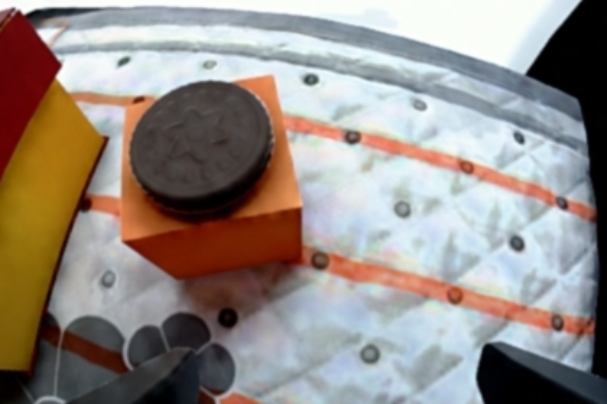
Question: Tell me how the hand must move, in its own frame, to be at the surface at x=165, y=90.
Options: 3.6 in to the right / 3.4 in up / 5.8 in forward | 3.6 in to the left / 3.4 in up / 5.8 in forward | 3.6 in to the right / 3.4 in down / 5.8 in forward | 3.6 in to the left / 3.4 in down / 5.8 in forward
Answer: 3.6 in to the left / 3.4 in up / 5.8 in forward

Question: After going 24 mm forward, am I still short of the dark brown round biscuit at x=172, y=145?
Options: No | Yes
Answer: Yes

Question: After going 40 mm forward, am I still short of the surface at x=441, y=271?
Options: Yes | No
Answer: Yes

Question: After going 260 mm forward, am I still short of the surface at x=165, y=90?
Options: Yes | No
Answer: No

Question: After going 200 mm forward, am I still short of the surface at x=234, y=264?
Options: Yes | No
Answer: No

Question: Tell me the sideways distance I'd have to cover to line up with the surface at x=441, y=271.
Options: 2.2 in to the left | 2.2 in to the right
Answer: 2.2 in to the right

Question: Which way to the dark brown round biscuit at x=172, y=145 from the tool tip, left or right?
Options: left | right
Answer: left

